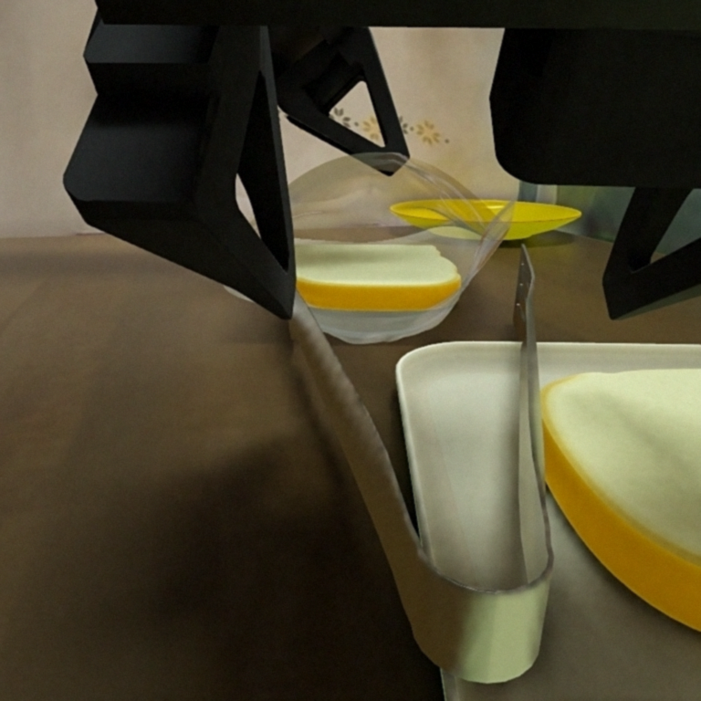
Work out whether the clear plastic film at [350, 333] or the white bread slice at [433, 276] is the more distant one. white bread slice
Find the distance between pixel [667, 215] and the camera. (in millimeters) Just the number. 135
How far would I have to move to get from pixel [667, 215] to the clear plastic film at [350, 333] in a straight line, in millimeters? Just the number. 154
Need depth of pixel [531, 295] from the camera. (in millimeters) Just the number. 218
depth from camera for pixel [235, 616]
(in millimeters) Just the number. 107
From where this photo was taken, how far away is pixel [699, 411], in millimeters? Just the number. 155
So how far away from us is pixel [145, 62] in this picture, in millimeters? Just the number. 83
